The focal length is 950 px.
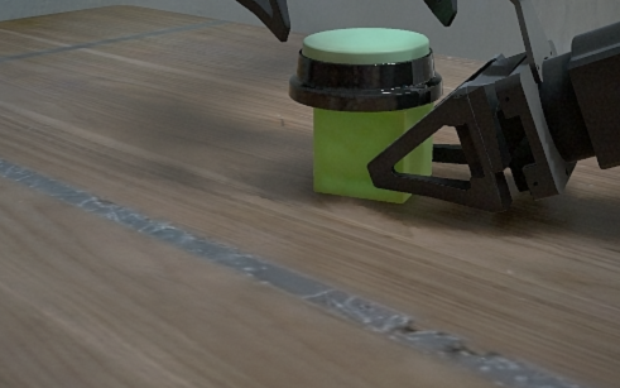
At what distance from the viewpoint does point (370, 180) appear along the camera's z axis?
0.54 m

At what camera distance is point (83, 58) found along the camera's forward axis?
939mm

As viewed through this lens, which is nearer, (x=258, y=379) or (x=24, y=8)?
(x=258, y=379)

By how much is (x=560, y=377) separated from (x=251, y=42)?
2.322ft

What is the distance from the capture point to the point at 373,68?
51.1cm

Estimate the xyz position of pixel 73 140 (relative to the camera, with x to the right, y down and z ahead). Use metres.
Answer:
(-0.166, -0.037, 0.663)

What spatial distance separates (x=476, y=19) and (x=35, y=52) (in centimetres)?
107.4

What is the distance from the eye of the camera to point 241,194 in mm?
554

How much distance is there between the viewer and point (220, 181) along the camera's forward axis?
1.890 ft

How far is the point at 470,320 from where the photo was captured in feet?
1.31

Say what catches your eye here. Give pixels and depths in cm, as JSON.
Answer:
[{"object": "round button", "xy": [409, 72], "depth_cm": 51.9}]

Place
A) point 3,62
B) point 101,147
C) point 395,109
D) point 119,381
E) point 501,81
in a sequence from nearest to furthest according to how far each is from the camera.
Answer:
1. point 119,381
2. point 501,81
3. point 395,109
4. point 101,147
5. point 3,62

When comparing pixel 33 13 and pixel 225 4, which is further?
pixel 225 4

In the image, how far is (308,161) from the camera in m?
0.61

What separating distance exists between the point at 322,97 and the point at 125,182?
140 millimetres

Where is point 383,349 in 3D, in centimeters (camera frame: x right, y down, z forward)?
(2.9, 6.2, 37.8)

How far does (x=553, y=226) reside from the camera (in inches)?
19.71

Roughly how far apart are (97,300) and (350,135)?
18.2cm
